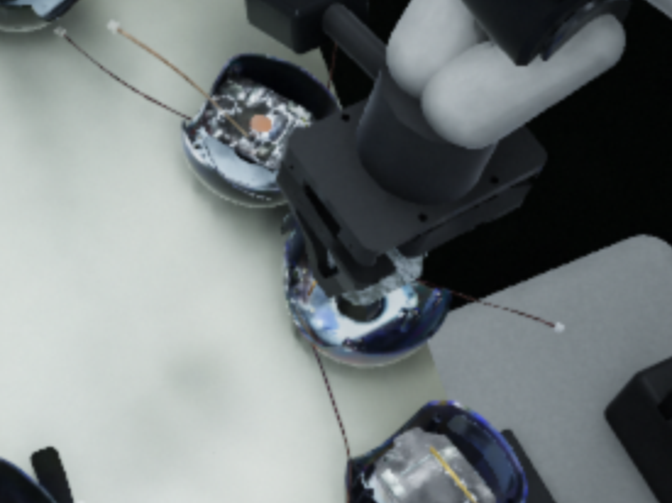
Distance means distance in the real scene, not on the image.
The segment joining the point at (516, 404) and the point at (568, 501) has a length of 0.10 m.
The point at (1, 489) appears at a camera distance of 0.70 m.
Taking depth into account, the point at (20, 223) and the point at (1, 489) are 0.15 m apart.
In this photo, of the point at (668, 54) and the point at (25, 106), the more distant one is the point at (668, 54).
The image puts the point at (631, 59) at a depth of 1.96 m.
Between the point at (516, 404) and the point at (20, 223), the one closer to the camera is the point at (20, 223).
